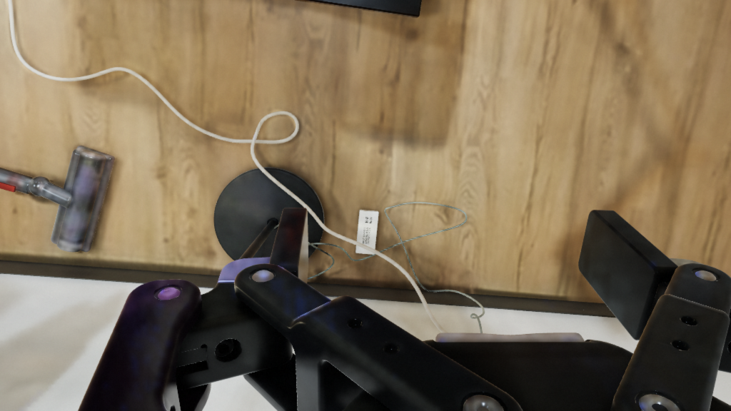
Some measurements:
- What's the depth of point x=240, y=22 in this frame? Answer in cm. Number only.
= 124.2
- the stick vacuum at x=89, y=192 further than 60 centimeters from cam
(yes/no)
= Yes.
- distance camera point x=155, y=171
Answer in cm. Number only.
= 131.2
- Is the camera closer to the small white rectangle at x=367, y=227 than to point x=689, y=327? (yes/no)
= No.
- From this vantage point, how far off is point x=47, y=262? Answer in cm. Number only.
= 135.3
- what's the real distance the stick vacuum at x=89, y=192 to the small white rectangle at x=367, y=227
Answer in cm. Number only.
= 68.0
